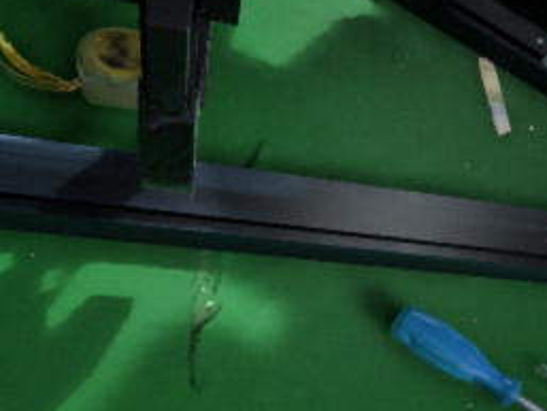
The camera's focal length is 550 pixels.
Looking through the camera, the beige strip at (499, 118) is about 0.515 metres away.
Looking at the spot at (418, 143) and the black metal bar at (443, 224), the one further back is the spot at (418, 143).
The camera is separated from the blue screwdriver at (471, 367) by 0.332 metres.
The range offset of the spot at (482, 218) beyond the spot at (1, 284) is 0.059 metres.
